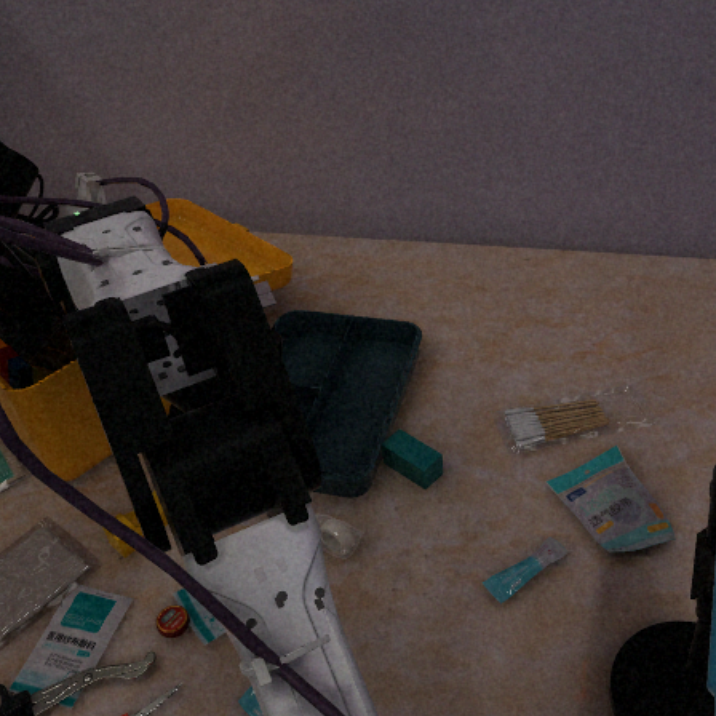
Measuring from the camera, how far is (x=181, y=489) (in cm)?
43.5

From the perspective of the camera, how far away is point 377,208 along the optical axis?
109.5cm

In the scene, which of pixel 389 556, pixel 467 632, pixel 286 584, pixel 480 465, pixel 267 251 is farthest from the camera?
pixel 267 251

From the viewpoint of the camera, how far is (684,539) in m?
0.754

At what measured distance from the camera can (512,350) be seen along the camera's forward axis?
94.5 centimetres

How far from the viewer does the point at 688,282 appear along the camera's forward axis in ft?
3.269

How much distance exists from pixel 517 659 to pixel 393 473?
8.21 inches

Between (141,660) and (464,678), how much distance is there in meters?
0.247

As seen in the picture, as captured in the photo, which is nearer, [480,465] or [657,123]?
[480,465]

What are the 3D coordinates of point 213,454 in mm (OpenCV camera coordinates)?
(-69, 46, 442)

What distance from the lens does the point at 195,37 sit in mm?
1009

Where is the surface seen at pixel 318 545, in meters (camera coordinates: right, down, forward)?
(-0.019, 0.091, 0.449)

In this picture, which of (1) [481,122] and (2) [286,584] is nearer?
(2) [286,584]

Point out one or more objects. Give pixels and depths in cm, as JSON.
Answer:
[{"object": "small teal packet", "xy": [502, 582], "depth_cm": 73.3}, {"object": "teal small block", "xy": [424, 461], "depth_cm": 81.1}, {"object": "black handled bandage scissors", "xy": [19, 708], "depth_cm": 69.3}]

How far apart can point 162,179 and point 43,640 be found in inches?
23.97

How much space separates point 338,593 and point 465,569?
0.346 ft

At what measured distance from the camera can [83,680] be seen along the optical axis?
70.4 cm

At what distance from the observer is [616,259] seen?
103.9cm
